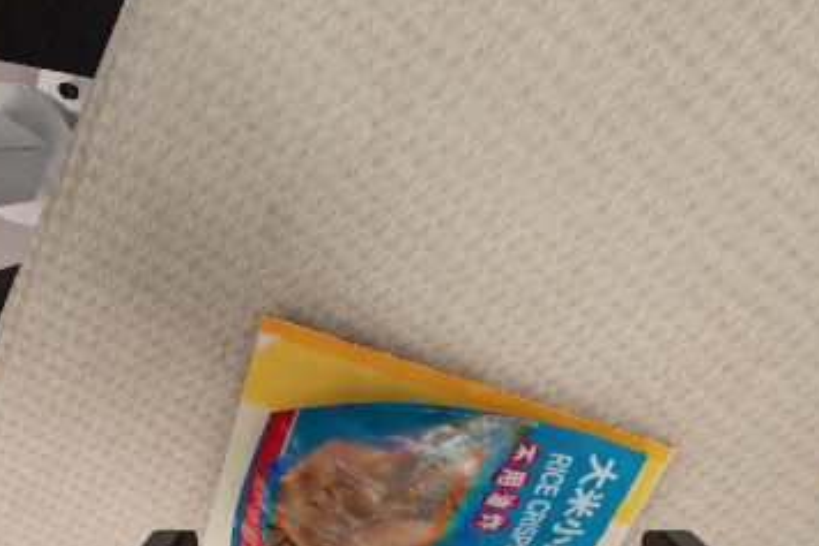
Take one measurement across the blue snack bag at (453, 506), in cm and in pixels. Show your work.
Physical size ≈ 18.4 cm
Opposite edges: (246, 472), (604, 531)
Apparent size = √((604 - 246)² + (531 - 472)²) = 363 px
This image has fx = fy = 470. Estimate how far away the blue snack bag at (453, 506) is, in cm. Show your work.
Depth = focal length × physical size / apparent size = 470 × 18.4 / 363 = 23.8 cm
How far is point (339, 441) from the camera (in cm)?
22.1
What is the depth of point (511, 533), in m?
0.229
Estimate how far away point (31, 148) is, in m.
0.542
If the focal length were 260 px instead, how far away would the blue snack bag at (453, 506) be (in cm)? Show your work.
Depth = focal length × physical size / apparent size = 260 × 18.4 / 363 = 13.2 cm
